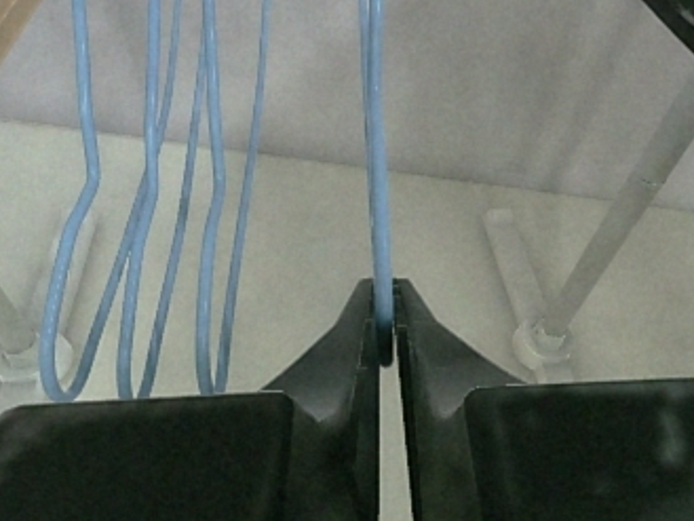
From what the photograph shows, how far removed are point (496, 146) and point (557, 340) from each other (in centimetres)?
26.8

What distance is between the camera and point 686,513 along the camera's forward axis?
0.03 metres

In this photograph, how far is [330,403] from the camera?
72 mm

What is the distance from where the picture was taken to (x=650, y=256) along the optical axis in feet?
2.12

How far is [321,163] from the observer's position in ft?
2.40

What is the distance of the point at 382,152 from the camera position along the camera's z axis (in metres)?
0.12

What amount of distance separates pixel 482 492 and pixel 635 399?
0.01m

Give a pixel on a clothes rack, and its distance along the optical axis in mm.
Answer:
(536,351), 529 mm

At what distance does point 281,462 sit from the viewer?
0.04 meters

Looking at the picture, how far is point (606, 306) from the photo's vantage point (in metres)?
0.60

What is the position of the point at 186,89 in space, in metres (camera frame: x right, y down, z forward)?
(-0.190, -0.214, 0.674)

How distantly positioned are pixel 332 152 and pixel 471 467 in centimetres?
70.1

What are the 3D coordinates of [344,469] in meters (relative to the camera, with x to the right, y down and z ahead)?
(0.000, 0.025, 0.065)

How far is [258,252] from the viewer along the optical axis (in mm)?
634
